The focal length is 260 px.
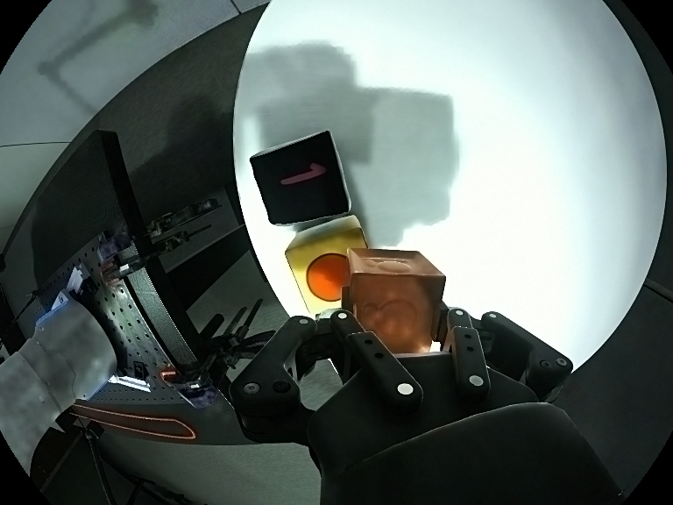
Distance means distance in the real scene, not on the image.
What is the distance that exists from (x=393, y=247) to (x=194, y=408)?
0.438 m

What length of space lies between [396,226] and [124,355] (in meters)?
0.479

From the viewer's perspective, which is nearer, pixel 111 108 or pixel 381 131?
pixel 381 131

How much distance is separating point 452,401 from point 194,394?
360 millimetres

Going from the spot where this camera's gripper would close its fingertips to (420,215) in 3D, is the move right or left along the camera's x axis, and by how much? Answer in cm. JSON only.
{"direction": "right", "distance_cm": 6.9}

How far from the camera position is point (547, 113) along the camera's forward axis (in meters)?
0.257

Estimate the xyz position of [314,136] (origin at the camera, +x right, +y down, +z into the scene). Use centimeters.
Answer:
(-1.9, -9.9, 20.9)

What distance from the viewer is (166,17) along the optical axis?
21.68 inches

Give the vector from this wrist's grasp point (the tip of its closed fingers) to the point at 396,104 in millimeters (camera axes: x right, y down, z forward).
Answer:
(37, -203, 96)

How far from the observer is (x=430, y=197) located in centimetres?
30.1

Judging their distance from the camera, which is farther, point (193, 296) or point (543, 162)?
point (193, 296)

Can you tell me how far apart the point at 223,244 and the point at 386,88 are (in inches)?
22.09

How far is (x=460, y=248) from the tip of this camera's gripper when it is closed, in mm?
200

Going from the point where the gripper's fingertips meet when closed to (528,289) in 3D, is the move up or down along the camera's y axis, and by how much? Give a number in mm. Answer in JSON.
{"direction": "down", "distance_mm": 30}

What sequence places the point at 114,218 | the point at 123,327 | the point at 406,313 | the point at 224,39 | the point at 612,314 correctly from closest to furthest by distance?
the point at 406,313 → the point at 114,218 → the point at 123,327 → the point at 612,314 → the point at 224,39

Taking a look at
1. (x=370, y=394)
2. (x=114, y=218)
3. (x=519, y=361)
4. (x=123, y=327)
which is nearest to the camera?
(x=370, y=394)

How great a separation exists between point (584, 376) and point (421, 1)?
5.617 feet

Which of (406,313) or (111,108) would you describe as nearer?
(406,313)

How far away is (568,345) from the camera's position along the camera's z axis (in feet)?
1.248

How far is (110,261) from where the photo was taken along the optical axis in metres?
0.271

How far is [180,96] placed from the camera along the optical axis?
0.868 meters

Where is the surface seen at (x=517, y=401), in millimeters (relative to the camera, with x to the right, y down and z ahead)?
(62, 51, 64)

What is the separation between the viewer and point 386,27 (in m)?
0.236

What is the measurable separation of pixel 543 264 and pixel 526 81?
279mm

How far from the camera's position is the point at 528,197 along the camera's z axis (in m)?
0.297

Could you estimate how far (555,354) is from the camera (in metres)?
0.080

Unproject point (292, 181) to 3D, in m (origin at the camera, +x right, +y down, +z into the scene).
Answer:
(-0.038, -0.062, 0.219)
